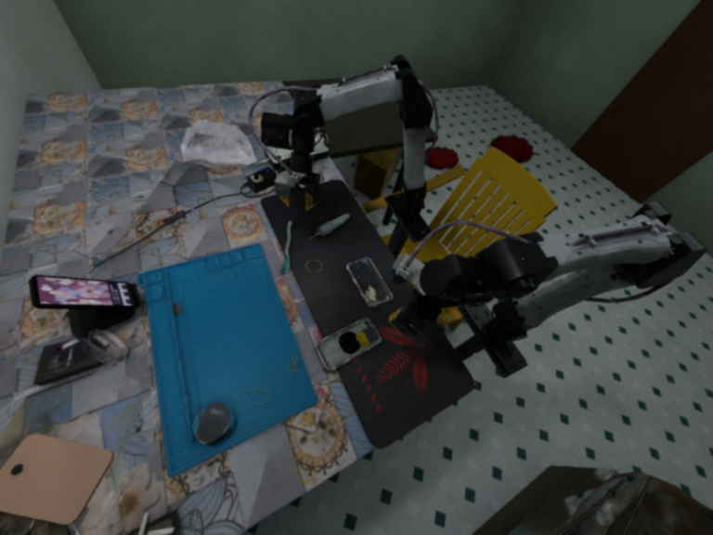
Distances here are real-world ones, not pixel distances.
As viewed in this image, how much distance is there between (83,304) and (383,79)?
2.472ft

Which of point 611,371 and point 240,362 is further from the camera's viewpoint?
point 611,371

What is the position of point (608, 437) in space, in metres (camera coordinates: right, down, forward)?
(1.260, 0.847, 1.386)

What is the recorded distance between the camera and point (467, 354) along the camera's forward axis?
2.783 ft

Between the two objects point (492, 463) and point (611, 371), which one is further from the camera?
point (611, 371)

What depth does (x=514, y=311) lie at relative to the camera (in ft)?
2.055

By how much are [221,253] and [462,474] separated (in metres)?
1.328

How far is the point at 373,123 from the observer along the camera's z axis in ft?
4.229

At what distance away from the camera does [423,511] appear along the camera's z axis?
1.113m

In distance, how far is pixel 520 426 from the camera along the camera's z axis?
1347mm

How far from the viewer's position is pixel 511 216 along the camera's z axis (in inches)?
41.37

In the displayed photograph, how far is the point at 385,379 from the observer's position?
2.155 ft

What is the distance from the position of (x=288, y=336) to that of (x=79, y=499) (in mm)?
409

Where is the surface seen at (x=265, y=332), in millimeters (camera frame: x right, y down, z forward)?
(-220, 157, 675)

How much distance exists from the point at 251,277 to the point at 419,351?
1.591 ft

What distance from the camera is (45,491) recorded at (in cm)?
42.8

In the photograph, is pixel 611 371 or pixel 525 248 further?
pixel 611 371
